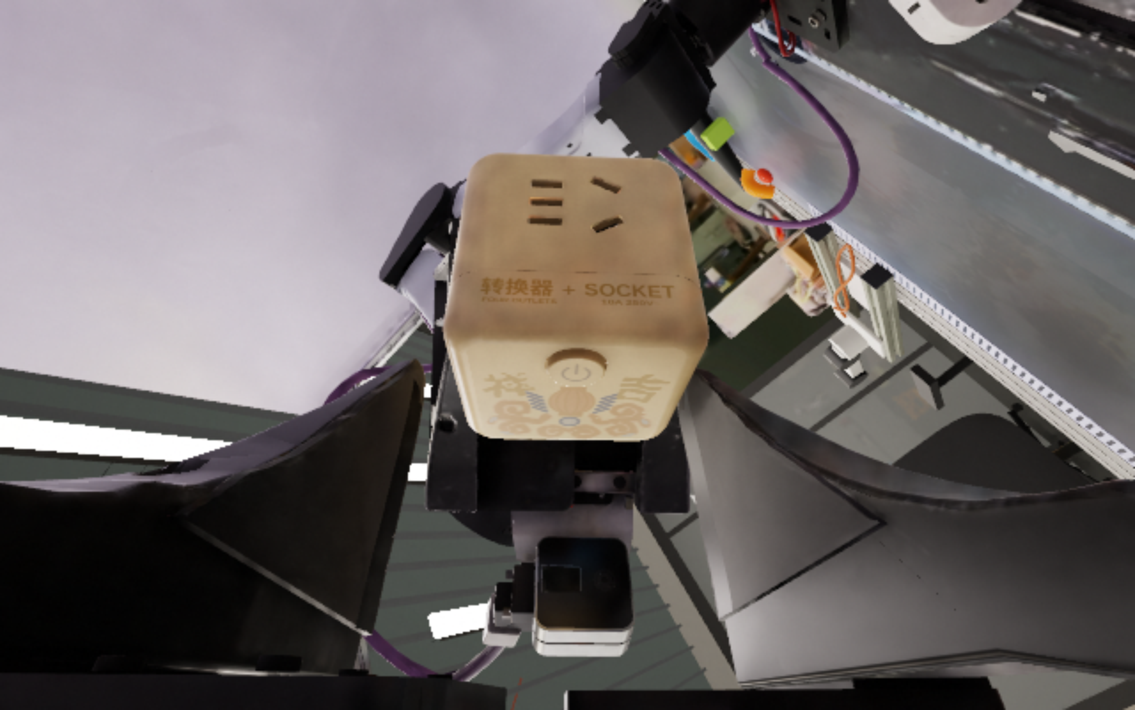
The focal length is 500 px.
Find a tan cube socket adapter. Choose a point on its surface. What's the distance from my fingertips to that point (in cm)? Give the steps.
Where the fingertips would meet: at (548, 353), depth: about 14.2 cm
Tan cube socket adapter: at (579, 267), depth: about 10.7 cm
Ahead = object depth - fingertip depth = 10.7 - 14.2 = -3.5 cm
Right of the fingertips: about 0.8 cm
Down from the fingertips: about -1.8 cm
Distance = sqrt(ahead^2 + right^2 + down^2) = sqrt((-3.5)^2 + 0.8^2 + (-1.8)^2) = 4.0 cm
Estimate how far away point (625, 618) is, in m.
0.203
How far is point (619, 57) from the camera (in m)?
0.391
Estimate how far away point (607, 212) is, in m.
0.117
